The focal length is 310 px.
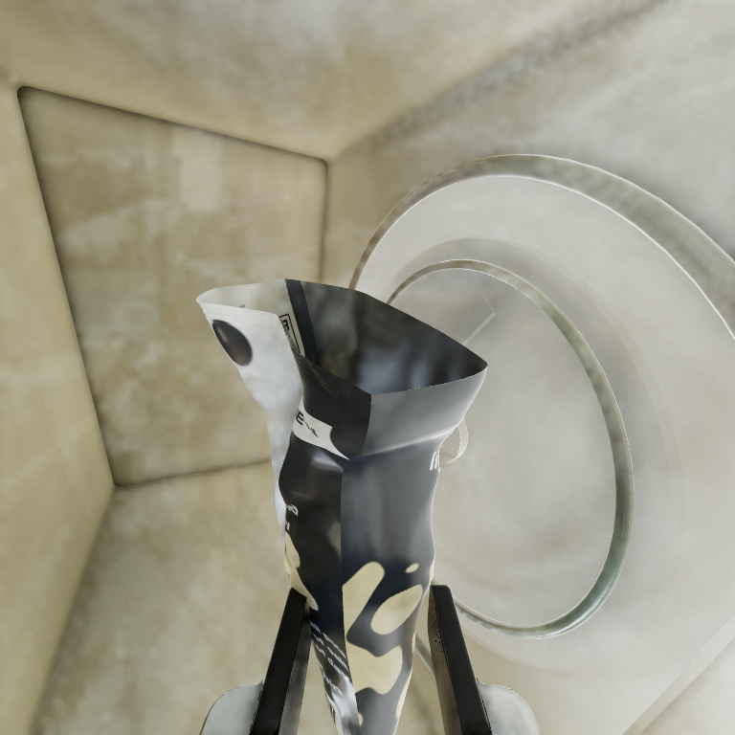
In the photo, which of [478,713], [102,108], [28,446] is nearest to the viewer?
[478,713]

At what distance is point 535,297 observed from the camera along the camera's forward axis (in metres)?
0.100

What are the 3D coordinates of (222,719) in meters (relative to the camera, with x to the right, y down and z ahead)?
(-0.035, 0.084, 0.073)

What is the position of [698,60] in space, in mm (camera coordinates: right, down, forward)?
(80, -74, 74)

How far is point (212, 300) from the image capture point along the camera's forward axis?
8.8 cm

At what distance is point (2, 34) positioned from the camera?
142mm

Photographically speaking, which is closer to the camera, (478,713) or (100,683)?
(478,713)

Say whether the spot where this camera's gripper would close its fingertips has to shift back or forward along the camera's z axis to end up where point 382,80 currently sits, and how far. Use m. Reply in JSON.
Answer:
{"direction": "forward", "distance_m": 0.032}

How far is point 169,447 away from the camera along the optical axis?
0.335 m

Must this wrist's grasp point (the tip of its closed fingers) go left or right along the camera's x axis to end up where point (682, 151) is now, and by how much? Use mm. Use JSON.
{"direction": "right", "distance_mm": 79}

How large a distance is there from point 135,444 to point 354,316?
30.3cm

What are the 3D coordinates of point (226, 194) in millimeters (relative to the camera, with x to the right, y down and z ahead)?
(-123, -151, 268)

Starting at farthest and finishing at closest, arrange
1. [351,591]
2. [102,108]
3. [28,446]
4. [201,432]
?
[201,432], [102,108], [28,446], [351,591]

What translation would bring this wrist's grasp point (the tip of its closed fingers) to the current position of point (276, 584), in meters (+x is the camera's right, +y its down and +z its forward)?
(-0.077, 0.099, 0.149)

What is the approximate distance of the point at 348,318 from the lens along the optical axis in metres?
0.158

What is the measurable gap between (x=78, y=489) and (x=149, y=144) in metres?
0.277

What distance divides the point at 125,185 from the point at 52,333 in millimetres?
125

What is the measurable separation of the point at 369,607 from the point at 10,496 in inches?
8.19

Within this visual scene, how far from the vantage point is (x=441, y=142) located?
154 millimetres

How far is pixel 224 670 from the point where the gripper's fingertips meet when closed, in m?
0.179

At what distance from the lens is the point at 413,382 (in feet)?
0.424

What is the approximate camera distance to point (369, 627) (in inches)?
3.85

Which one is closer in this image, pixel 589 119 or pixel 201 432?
pixel 589 119

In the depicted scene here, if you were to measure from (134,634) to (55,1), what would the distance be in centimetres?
34.3

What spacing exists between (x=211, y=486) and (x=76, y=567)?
122 millimetres

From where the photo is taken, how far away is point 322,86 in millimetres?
153
